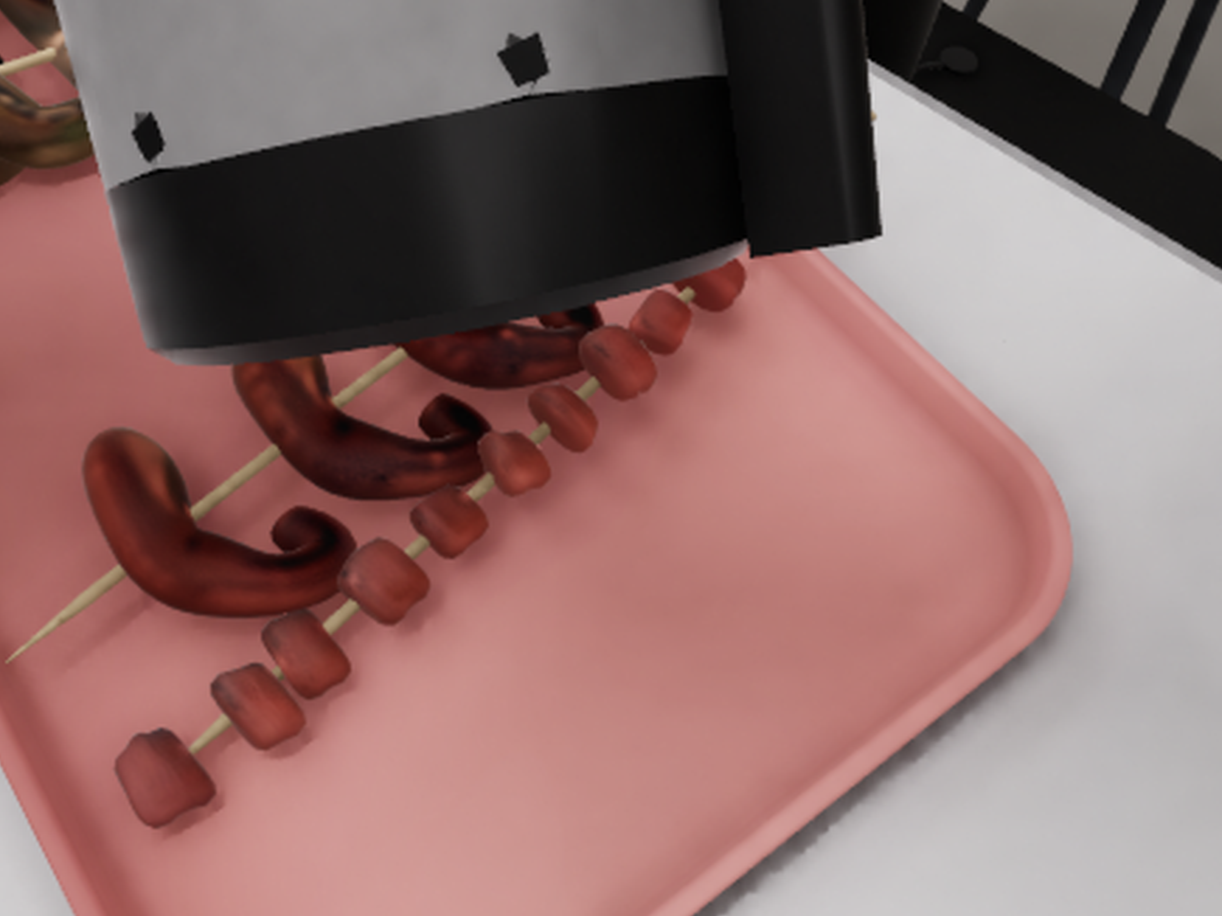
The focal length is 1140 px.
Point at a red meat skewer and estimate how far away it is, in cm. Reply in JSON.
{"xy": [265, 717], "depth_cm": 21.7}
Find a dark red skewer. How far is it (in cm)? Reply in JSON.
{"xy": [296, 425], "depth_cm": 24.2}
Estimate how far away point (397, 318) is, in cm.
9.2
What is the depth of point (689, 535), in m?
0.252
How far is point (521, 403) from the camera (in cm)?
26.9
